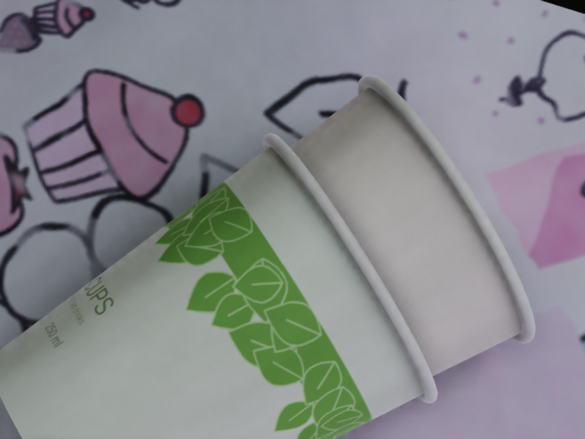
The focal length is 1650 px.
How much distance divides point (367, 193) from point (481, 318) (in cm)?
3.8

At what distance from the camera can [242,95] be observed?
0.441 meters

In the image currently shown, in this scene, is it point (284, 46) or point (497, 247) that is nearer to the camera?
point (497, 247)

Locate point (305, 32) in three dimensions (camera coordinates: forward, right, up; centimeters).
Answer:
(44.5, 0.3, 5.0)

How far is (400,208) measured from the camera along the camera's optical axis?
35.6 centimetres

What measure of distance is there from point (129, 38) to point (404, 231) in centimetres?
11.8

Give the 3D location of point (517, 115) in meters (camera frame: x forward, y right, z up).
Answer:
(0.444, 0.060, 0.028)

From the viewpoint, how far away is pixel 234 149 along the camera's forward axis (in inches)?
17.18

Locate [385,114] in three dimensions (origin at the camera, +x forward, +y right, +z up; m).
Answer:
(0.367, 0.021, 0.023)

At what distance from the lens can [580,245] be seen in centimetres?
42.8

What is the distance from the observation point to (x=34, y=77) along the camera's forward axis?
1.427 feet

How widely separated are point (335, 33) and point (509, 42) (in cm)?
4.7

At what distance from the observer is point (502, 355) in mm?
414

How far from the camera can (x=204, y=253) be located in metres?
0.361

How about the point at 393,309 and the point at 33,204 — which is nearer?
the point at 393,309

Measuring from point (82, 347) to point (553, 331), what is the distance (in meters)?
0.125

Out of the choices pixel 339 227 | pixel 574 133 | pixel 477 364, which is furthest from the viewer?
pixel 574 133

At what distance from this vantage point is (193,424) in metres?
0.355

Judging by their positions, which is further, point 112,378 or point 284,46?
point 284,46

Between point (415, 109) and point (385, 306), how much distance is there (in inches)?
4.13

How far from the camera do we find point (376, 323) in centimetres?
35.5

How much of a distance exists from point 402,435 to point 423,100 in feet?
0.303

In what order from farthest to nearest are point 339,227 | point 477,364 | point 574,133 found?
1. point 574,133
2. point 477,364
3. point 339,227
